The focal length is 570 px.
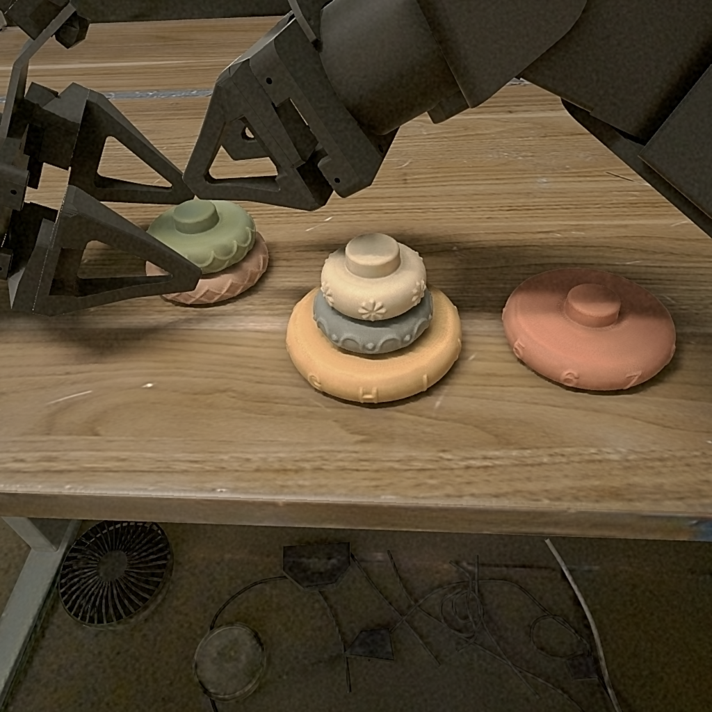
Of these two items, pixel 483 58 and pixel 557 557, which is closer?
pixel 483 58

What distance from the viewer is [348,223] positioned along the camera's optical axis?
399 mm

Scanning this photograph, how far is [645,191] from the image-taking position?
0.408 m

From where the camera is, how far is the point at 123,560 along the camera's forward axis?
1058mm

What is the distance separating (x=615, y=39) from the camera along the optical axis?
0.192m

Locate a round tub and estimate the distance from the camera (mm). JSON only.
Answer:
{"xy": [217, 669], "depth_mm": 936}

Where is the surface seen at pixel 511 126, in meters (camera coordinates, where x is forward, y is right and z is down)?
(0.493, 0.135, -0.199)

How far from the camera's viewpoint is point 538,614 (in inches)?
40.86

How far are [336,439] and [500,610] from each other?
931 millimetres

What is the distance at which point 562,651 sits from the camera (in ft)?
3.254

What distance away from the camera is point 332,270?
272mm

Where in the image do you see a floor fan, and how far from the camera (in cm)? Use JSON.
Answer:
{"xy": [120, 587], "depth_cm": 105.6}

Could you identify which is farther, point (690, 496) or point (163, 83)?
point (163, 83)

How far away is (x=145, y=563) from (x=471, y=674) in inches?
24.21

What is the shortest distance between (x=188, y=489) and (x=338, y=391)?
82mm

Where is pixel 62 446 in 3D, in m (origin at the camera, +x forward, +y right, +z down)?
(0.273, -0.141, 0.044)

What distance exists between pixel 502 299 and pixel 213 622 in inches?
37.67

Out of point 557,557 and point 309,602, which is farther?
point 309,602

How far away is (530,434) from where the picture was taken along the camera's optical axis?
264mm
